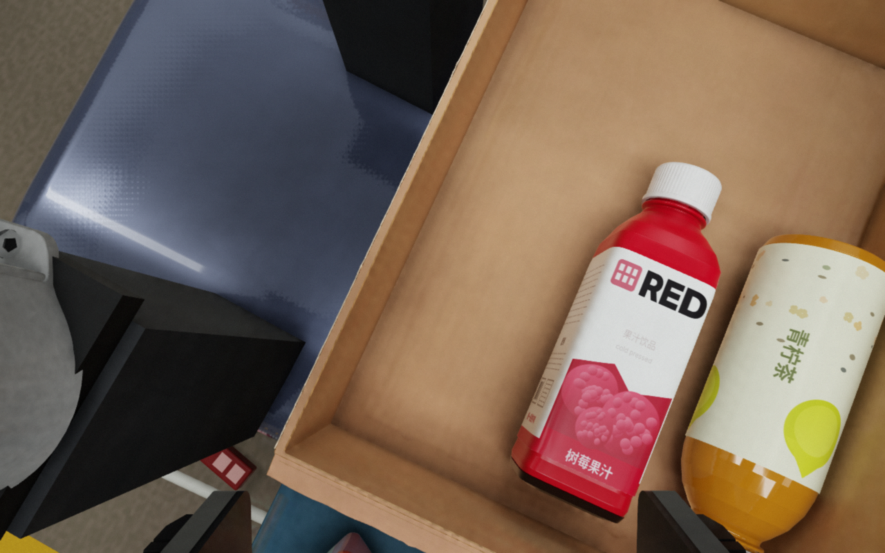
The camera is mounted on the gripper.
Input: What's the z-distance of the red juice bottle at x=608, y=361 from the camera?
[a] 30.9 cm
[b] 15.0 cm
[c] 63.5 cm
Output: [a]
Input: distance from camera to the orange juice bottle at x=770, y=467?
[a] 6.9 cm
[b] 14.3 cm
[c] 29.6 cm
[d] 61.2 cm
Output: [c]
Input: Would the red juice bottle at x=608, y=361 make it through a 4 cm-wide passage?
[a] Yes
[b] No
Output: [b]
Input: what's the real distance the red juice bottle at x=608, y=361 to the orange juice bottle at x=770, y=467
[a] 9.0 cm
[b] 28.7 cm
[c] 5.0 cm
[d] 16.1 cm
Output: [a]
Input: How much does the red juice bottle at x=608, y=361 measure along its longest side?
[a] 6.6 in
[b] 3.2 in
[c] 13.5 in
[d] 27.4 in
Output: [a]
